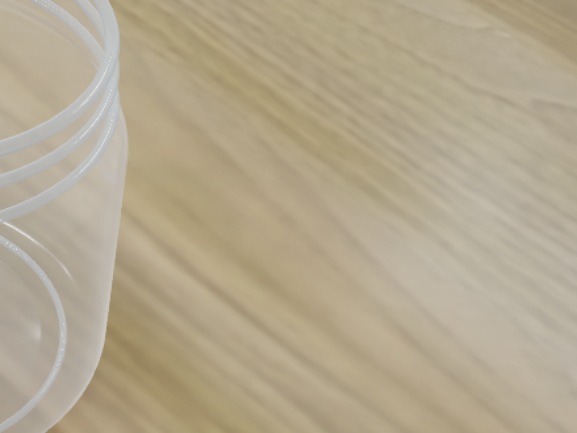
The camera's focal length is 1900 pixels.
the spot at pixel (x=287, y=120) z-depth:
437mm.
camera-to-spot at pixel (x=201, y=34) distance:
458mm.
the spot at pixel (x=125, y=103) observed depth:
433mm.
